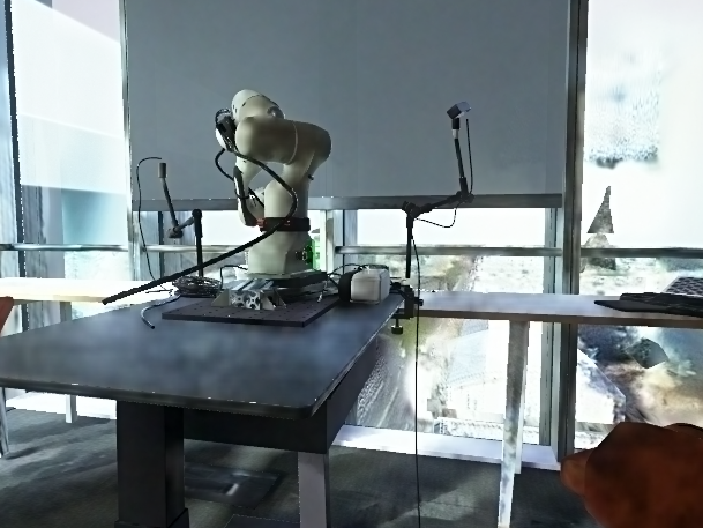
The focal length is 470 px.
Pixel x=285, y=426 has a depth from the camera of 716 millimetres.
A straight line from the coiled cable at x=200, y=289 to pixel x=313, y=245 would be 316 millimetres long.
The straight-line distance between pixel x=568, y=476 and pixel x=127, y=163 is 2273 millimetres.
